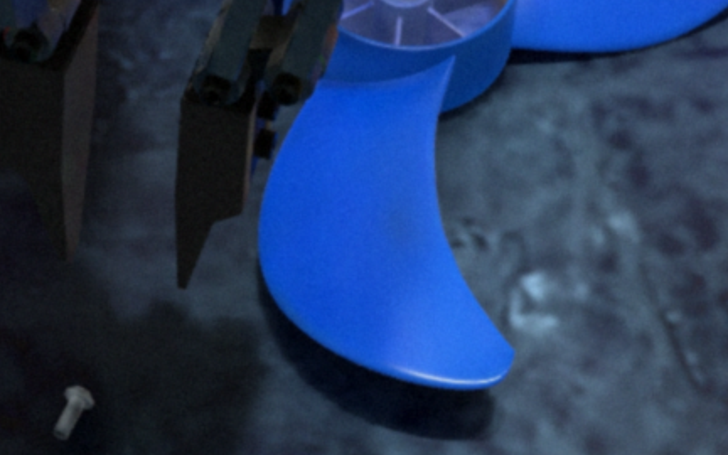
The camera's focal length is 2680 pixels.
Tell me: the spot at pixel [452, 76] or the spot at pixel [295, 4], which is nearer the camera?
The spot at pixel [295, 4].
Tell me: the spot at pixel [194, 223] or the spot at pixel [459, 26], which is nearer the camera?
The spot at pixel [194, 223].
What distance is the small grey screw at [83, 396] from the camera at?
51.8 centimetres.
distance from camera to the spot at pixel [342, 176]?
55.1 centimetres.
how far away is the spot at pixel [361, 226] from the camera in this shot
54.1 centimetres.
